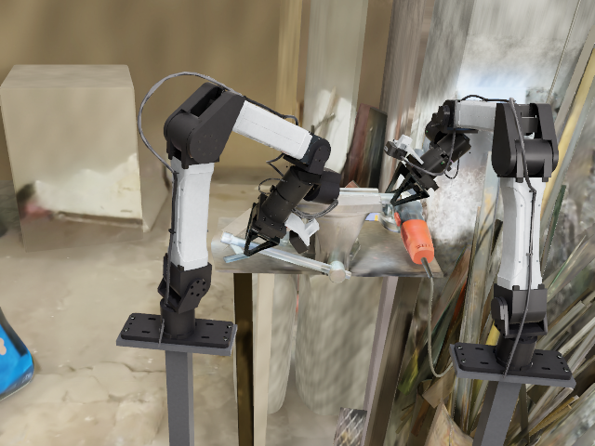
From the camera's viewpoint, the closer of the spot at (281,148) and the diamond-patterned metal strip @ (350,433) is the spot at (281,148).
The spot at (171,364) and the diamond-patterned metal strip @ (350,433) are 0.755 meters apart.
Along the camera's viewing axis, the spot at (189,111) is 0.924 meters out.
The photo places the spot at (170,416) at a depth of 1.145 meters.
The spot at (544,309) and the spot at (189,111) are 0.693 meters apart.
Straight-line distance, the spot at (170,416) to the spot at (560,170): 1.082 meters.
Of the spot at (544,309) and the spot at (342,190), the one sitting further away is the spot at (342,190).
Given the spot at (171,364) and the spot at (560,170), the farther one from the lens is the spot at (560,170).
